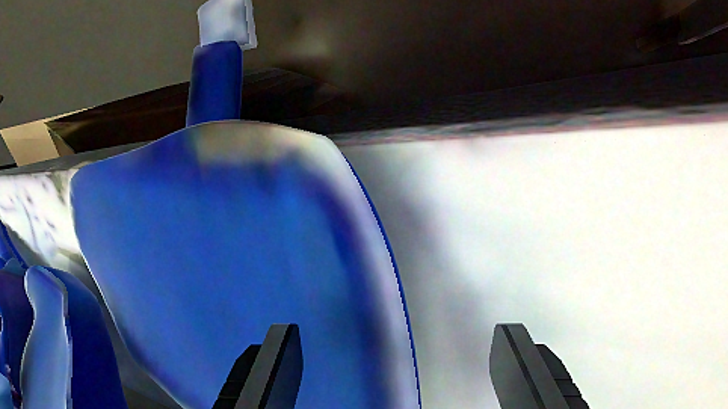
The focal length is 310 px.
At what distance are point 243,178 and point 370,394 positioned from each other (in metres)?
0.085

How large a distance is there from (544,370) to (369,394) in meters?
0.056

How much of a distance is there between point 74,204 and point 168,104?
0.619m

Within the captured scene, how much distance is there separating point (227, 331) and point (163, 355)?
0.207 feet

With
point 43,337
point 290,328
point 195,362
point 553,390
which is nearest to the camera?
point 553,390

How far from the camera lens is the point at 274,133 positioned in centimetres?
10.5

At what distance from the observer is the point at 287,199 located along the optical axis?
109 millimetres

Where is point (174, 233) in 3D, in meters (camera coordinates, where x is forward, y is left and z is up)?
(0.144, 0.082, -0.012)

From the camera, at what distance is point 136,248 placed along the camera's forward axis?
16.4 cm

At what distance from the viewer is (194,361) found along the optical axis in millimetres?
160

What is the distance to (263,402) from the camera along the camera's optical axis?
73 mm

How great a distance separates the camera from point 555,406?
0.067 m

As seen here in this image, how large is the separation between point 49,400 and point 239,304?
0.178 metres

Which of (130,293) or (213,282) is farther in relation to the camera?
(130,293)

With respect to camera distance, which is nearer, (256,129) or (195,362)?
(256,129)

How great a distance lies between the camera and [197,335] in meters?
0.153

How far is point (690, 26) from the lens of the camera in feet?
1.624

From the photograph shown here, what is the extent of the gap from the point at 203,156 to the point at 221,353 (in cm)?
8.7

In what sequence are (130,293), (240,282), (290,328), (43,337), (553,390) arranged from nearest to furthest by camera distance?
(553,390), (290,328), (240,282), (130,293), (43,337)

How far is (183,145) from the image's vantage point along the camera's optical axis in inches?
5.11

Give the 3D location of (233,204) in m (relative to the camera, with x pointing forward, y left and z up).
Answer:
(0.122, 0.048, 0.001)

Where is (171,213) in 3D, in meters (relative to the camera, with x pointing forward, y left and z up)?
(0.143, 0.082, -0.003)

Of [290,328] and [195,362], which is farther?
[195,362]
